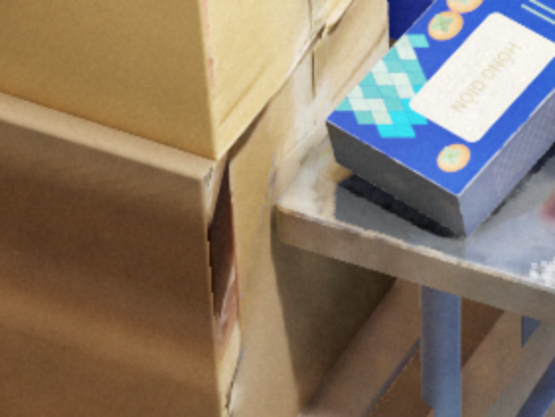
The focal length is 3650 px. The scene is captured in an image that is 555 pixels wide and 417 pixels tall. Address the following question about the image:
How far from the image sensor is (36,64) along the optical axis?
7.186 feet

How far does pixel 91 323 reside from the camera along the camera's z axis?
228.8cm

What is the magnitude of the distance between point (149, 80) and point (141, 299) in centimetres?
16.7

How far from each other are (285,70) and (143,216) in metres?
0.124

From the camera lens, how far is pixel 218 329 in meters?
2.239

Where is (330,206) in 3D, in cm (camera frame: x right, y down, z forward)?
(3.3, -0.1, 224.6)

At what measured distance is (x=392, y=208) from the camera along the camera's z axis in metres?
2.243

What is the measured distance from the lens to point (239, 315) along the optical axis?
2.264m

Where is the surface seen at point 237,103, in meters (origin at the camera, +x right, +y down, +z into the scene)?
(-0.023, -0.062, 2.165)

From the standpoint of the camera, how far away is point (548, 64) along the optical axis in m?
2.226

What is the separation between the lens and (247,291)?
2.265m

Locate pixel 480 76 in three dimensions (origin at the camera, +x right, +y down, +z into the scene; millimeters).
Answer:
(124, -81, 2229)

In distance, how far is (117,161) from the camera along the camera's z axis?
2183mm

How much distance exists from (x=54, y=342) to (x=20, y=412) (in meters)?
0.081

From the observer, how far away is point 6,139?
221.9cm

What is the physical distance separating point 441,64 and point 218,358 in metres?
0.227
